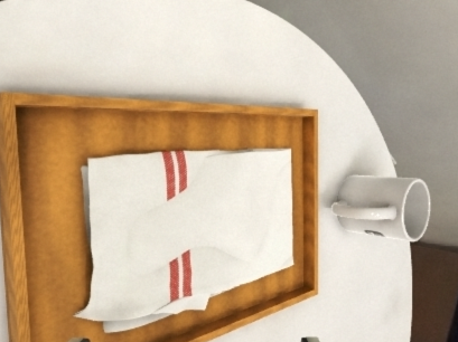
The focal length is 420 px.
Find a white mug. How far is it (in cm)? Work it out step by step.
Position in the image: (360, 201)
Edges: (379, 235), (382, 176)
Apparent size = sqrt((382 - 379)**2 + (235 - 176)**2) = 59 px
True size ~ 7.9 cm
Distance = focal length * true size / apparent size = 420 * 7.9 / 59 = 56.2 cm
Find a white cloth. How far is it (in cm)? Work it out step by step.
Position in the image: (226, 222)
Edges: (179, 151), (184, 310)
Apparent size = sqrt((184 - 179)**2 + (310 - 151)**2) = 159 px
True size ~ 14.7 cm
Distance = focal length * true size / apparent size = 420 * 14.7 / 159 = 38.8 cm
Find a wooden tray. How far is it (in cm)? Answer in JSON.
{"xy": [56, 102], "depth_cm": 30.2}
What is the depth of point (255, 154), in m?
0.449
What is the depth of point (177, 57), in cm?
39.9
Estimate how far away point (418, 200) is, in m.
0.575
